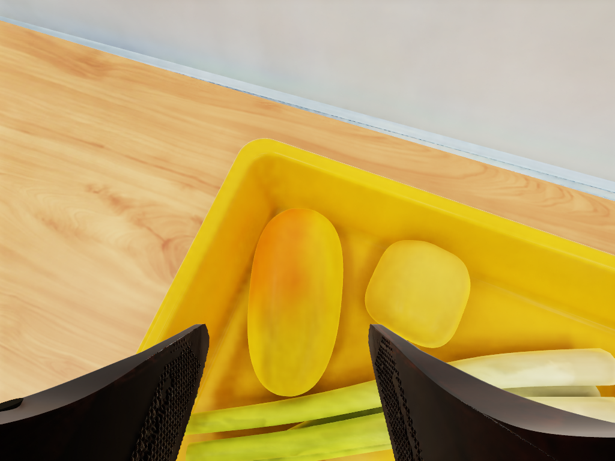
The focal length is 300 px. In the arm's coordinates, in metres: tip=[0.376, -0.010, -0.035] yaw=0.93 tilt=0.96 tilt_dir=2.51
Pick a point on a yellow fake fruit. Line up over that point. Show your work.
Yellow fake fruit: pixel (405, 289)
Spot straight below the gripper: (293, 321)
Gap right in the image ≈ 0.065 m
Gap up in the image ≈ 0.018 m
Image right, in the arm's axes = (cos(yaw), sin(yaw)) = (cos(0.93), sin(0.93)) = (0.598, 0.802)
Image up, in the arm's axes = (-sin(yaw), cos(yaw)) = (-0.802, 0.598)
Move = gap right * image right + gap up * image up = 0.065 * (0.598, 0.802) + 0.018 * (-0.802, 0.598) = (0.024, 0.063) m
Goal = tip + move = (0.376, -0.010) + (0.024, 0.063) = (0.400, 0.053) m
Distance to move = sqrt(0.024^2 + 0.063^2) = 0.067 m
Already lined up (within 0.02 m)? 0.067 >= 0.02, so no
